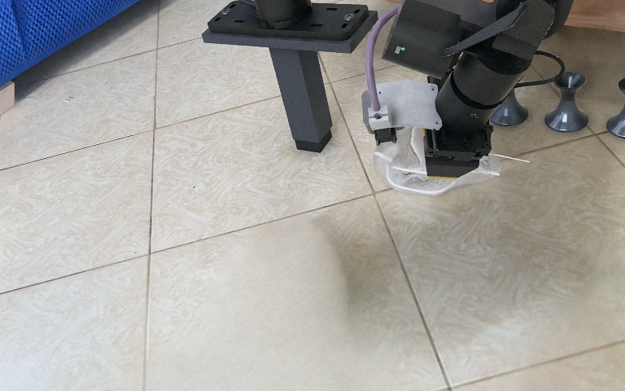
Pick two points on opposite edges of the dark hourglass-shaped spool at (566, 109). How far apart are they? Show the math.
True span ≈ 7.7 cm
Edge pixels: (566, 71), (566, 132)
Span in pixels = 132 - 71 = 61 px
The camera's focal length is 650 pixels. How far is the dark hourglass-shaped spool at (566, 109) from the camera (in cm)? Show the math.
Depth = focal length * true span / span in pixels = 650 * 7.7 / 61 = 82.0 cm
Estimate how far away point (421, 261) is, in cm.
71.4
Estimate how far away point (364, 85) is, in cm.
101.0
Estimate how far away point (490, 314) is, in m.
0.644
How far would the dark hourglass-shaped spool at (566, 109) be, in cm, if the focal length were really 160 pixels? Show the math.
Depth = focal length * true span / span in pixels = 160 * 7.7 / 61 = 20.2 cm
